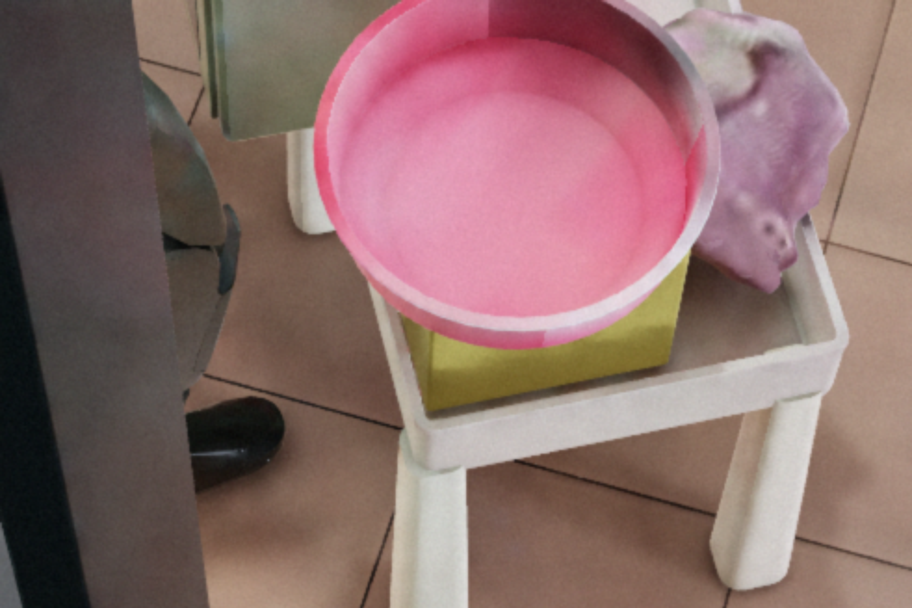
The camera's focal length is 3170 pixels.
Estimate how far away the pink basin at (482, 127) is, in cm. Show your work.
Real size ~ 27.9 cm
Opposite edges: (315, 174), (718, 174)
Size in pixels = 718 - 315 = 403 px
Distance = focal length * real size / size in pixels = 3170 * 27.9 / 403 = 219.5 cm
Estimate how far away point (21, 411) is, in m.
1.229
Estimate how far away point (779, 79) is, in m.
2.433
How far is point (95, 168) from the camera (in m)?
1.194
